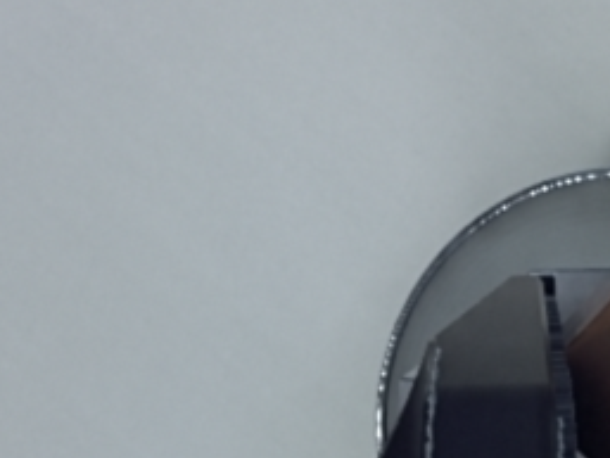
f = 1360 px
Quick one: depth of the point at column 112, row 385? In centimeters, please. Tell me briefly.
The depth of the point at column 112, row 385 is 25.1cm.
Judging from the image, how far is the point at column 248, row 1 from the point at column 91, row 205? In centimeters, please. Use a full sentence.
The distance from the point at column 248, row 1 to the point at column 91, row 205 is 4.8cm.
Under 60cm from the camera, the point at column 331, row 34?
yes
